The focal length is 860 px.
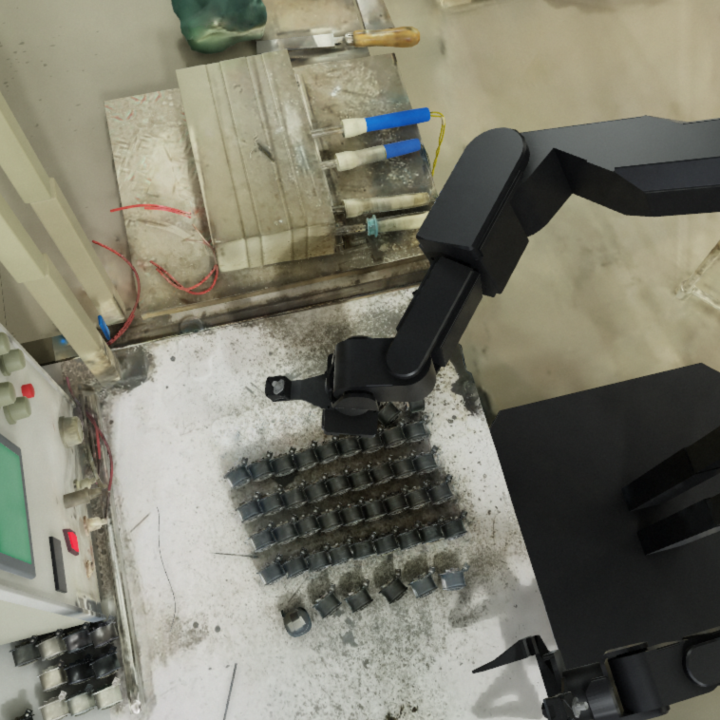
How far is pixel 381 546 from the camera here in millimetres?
1100

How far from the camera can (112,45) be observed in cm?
141.3

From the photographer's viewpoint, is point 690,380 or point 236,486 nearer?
point 236,486

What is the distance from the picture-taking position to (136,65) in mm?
1400

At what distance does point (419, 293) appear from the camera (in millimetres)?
955

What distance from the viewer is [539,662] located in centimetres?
100.1

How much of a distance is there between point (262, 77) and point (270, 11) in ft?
0.82

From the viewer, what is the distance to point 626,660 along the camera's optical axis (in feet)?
3.06

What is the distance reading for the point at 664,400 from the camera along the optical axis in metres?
1.91

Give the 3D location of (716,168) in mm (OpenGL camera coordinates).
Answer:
(362, 194, -869)

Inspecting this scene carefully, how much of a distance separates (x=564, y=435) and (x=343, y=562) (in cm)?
91.1

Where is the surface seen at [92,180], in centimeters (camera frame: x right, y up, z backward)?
(-41.3, 27.8, -132.2)

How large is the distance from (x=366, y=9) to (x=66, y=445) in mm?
877

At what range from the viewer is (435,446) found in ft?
3.76

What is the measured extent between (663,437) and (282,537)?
43.04 inches

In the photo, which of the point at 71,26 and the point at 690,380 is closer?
the point at 71,26

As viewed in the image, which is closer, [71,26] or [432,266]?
[432,266]
